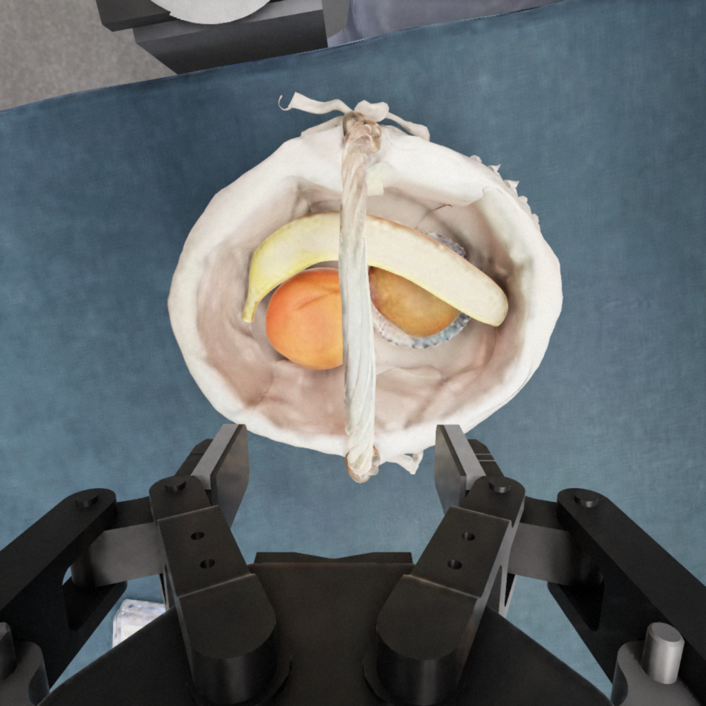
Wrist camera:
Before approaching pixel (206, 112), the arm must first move 11 centimetres to the left and 15 centimetres up.
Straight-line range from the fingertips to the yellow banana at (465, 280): 19 centimetres.
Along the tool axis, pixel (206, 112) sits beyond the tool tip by 27 centimetres.
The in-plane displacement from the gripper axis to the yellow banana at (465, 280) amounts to 8 centimetres to the right and 4 centimetres up.
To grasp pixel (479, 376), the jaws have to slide right.
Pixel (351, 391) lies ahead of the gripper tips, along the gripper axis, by 5 centimetres.
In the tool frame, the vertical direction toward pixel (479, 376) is down.
